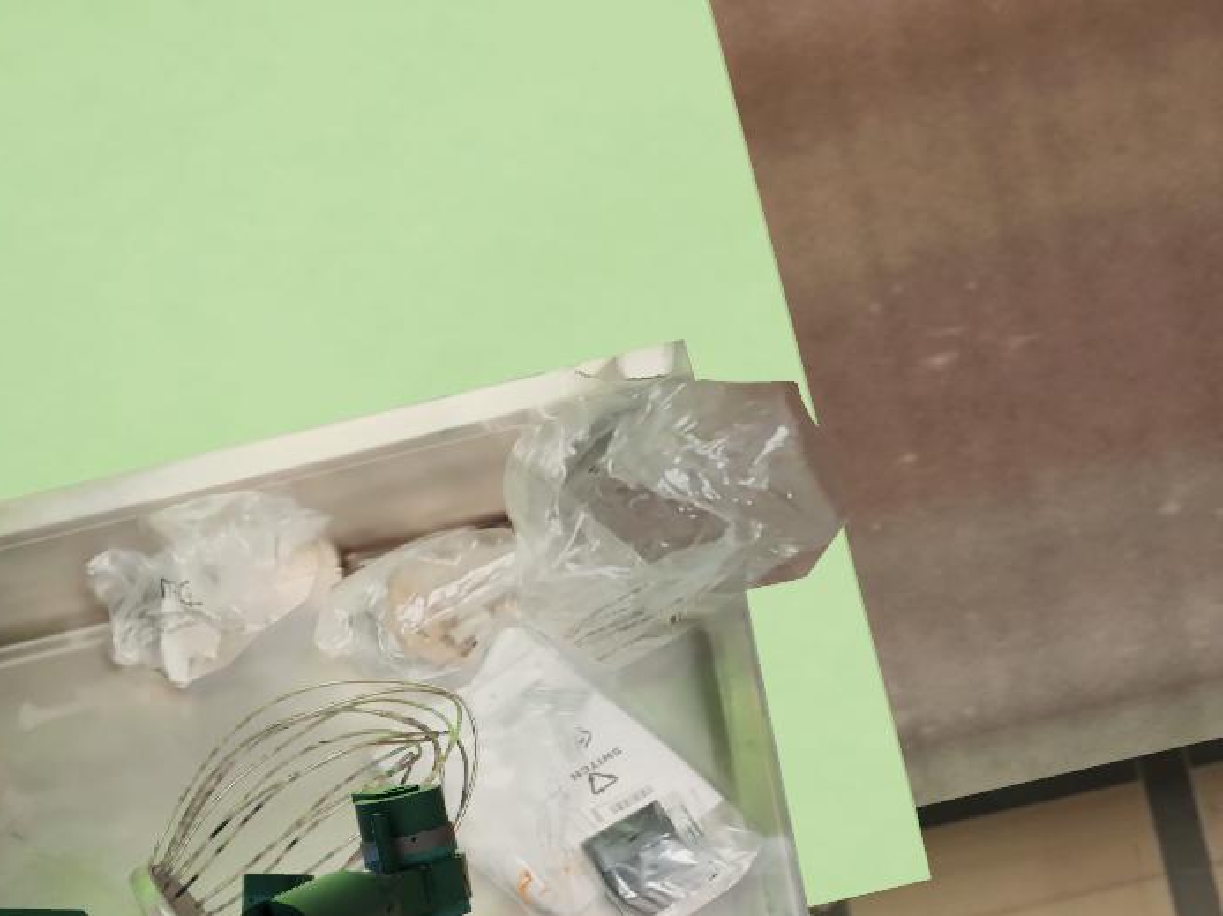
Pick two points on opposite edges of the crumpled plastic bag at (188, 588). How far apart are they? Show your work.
Actual span ≈ 18.0 cm
Edges: (116, 650), (280, 510)
Span in pixels = √((280 - 116)² + (650 - 510)²) = 216 px
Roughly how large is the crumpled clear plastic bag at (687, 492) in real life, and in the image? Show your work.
Actual span ≈ 28.5 cm
Edges: (510, 581), (818, 428)
Span in pixels = √((818 - 510)² + (581 - 428)²) = 344 px
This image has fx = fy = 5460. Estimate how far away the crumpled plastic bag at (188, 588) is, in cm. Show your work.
Distance from the camera = focal length × actual span / span in pixels = 5460 × 18.0 / 216 = 455.0 cm
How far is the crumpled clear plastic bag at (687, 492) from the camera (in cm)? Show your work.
Distance from the camera = focal length × actual span / span in pixels = 5460 × 28.5 / 344 = 452.4 cm
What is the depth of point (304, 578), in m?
4.580
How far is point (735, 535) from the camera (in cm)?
445.1
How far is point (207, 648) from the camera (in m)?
4.559
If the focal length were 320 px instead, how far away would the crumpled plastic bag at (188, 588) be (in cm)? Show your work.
Distance from the camera = focal length × actual span / span in pixels = 320 × 18.0 / 216 = 26.7 cm
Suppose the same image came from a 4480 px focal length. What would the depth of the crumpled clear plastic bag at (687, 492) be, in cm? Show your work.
Distance from the camera = focal length × actual span / span in pixels = 4480 × 28.5 / 344 = 371.2 cm
